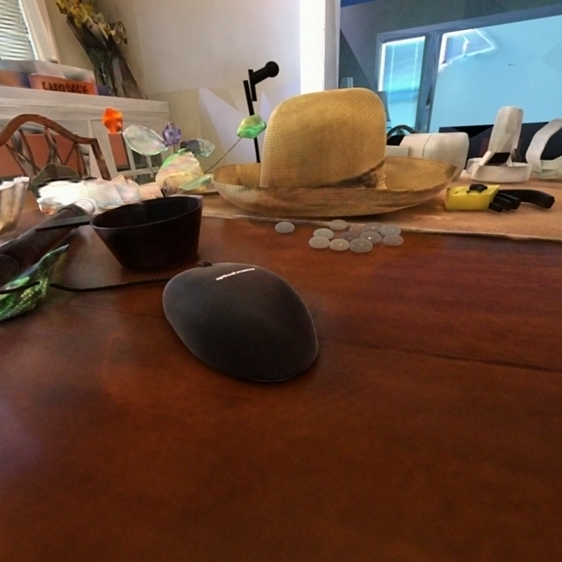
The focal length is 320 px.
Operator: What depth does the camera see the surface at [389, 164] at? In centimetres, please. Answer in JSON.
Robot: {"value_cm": 55.7}
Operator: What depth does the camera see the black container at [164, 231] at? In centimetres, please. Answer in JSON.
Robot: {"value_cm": 23.8}
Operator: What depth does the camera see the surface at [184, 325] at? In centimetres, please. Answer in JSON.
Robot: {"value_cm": 15.1}
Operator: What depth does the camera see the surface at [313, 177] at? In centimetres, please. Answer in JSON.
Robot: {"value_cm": 40.0}
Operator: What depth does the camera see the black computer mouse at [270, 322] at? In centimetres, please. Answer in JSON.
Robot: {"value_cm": 13.6}
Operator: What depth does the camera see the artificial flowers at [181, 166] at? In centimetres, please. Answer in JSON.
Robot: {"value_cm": 55.8}
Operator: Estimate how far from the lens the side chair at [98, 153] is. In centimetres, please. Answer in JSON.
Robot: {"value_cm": 120.4}
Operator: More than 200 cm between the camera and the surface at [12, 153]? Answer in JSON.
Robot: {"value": false}
